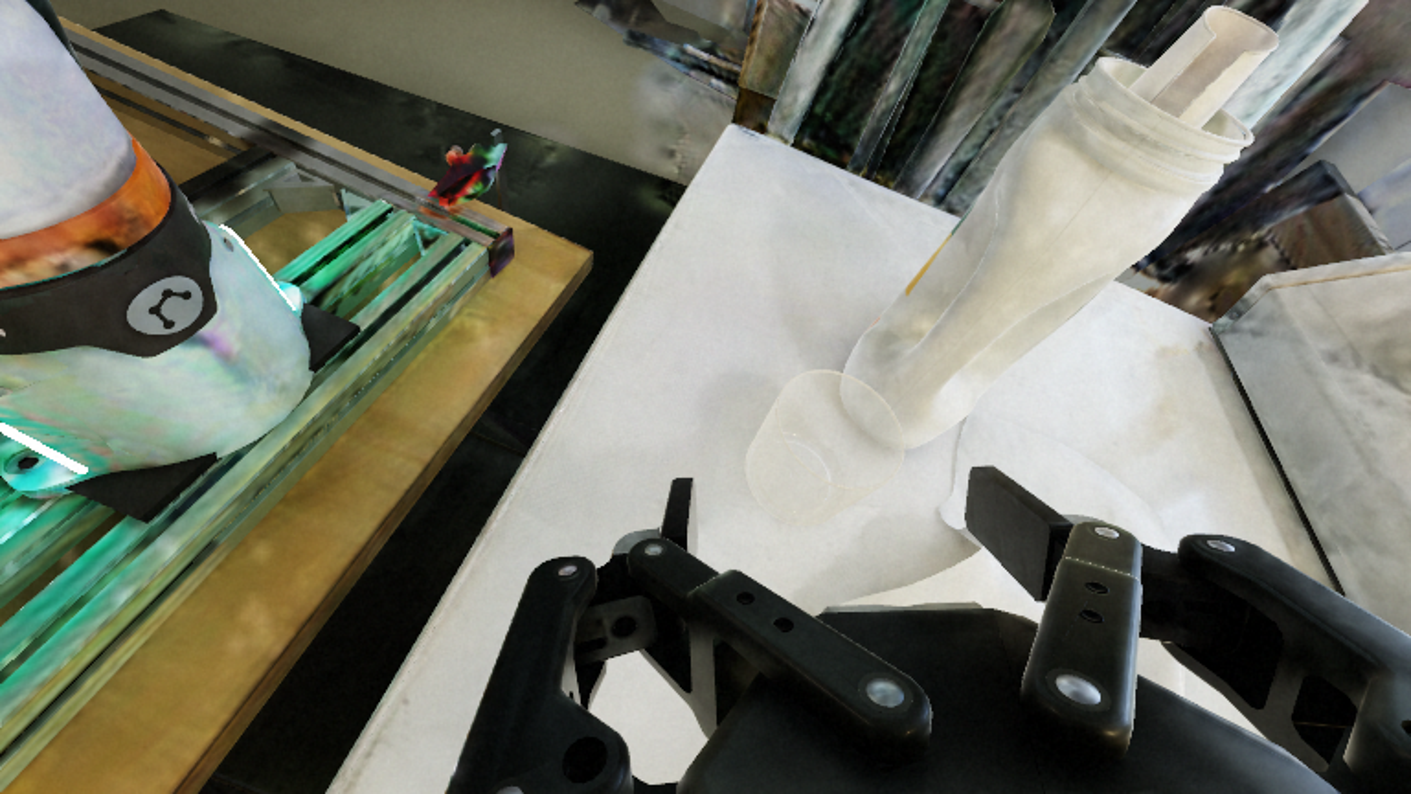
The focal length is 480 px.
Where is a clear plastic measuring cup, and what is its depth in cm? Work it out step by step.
Position in the image: (851, 456)
Edges: (749, 490), (884, 400)
Size in pixels = √((884 − 749)² + (490 − 400)²) = 162 px
Actual size ≈ 8.3 cm
Depth = focal length × actual size ÷ size in pixels = 480 × 8.3 ÷ 162 = 24.6 cm
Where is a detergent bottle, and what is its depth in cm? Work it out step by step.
Position in the image: (1046, 250)
Edges: (1002, 158), (1123, 271)
Size in pixels = √((1123 − 1002)² + (271 − 158)²) = 166 px
Actual size ≈ 7.4 cm
Depth = focal length × actual size ÷ size in pixels = 480 × 7.4 ÷ 166 = 21.4 cm
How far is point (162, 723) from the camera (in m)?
0.269
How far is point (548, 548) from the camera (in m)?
0.224
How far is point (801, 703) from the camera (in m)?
0.070
